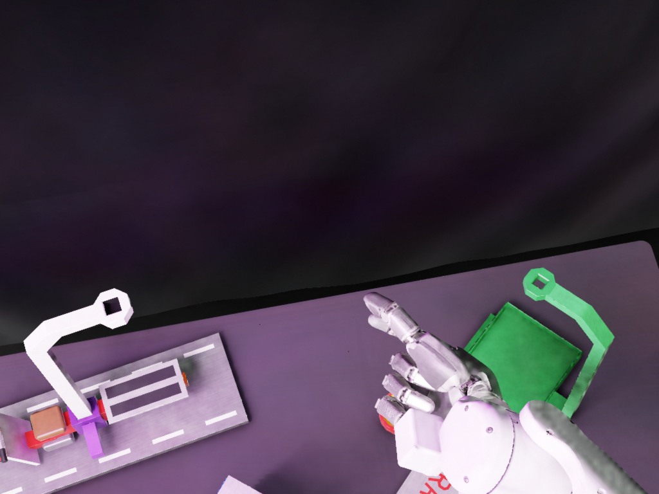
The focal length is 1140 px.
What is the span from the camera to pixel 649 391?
127.7 centimetres

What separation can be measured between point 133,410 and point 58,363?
15.2cm

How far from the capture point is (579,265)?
1.345 metres

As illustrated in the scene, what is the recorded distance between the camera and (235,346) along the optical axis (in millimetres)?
1321

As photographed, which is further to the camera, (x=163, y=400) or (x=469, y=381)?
(x=163, y=400)

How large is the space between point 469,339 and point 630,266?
0.212m

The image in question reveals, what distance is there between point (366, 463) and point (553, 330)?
0.871 feet

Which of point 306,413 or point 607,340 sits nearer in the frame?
point 607,340

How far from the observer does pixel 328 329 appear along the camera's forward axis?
4.346 feet

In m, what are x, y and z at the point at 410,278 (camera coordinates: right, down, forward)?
(0.155, 0.061, 2.170)

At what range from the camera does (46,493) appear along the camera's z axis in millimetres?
1251

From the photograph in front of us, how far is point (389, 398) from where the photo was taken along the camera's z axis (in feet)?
3.556

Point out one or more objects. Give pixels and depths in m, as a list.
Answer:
- green tray (520, 360): 1.295 m
- bent bar (112, 310): 1.042 m
- purple block (96, 448): 1.222 m

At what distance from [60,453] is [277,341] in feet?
0.894

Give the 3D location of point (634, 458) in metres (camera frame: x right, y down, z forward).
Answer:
(0.334, 0.232, 1.246)

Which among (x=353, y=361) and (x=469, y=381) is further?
(x=353, y=361)

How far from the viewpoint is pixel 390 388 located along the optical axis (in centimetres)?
107.8

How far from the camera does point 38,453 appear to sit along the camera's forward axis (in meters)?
1.267
